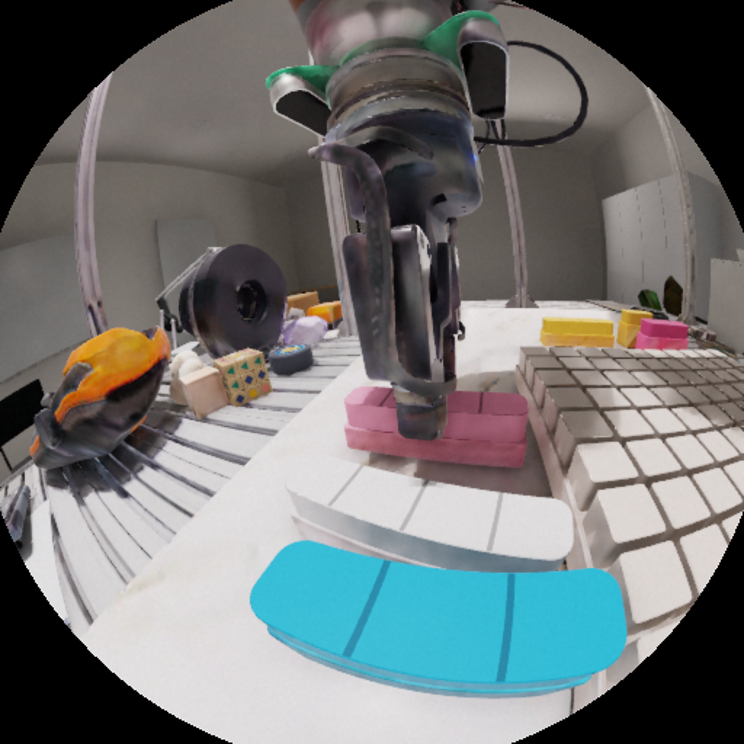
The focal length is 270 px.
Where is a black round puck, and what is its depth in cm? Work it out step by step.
Location: (300, 362)
Edge pixels: (270, 363), (312, 355)
Size in the image = sqrt((312 - 270)^2 + (363 - 355)^2) = 43 px
Real size ≈ 6.4 cm
Distance = focal length * real size / size in the image = 270 * 6.4 / 43 = 40.2 cm
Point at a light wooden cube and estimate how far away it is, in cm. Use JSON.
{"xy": [198, 390], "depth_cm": 27.9}
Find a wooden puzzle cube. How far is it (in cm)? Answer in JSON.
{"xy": [243, 379], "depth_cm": 30.4}
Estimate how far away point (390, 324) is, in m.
0.083
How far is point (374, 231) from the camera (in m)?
0.073
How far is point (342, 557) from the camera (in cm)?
6.1
